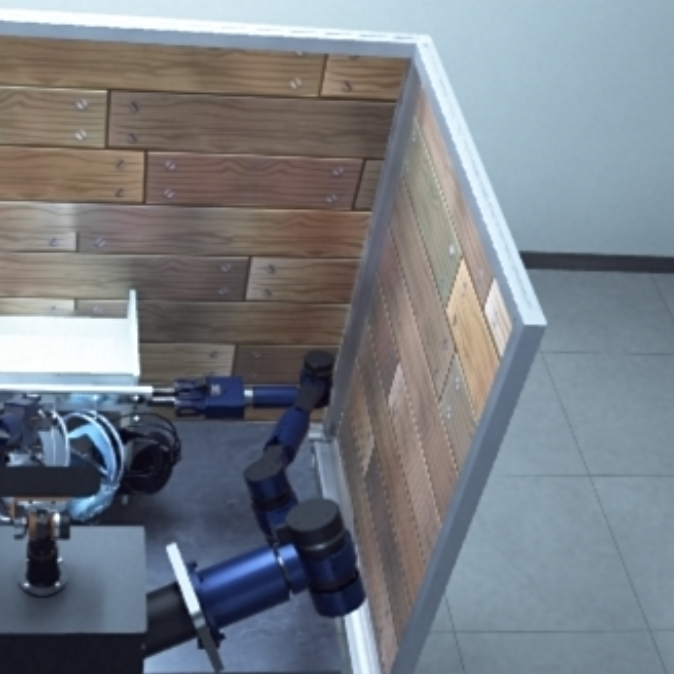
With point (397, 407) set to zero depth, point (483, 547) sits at 1.3 m.
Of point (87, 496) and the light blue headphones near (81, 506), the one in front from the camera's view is point (87, 496).
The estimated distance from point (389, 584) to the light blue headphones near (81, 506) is 0.6 m.
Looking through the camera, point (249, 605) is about 1.6 m away.
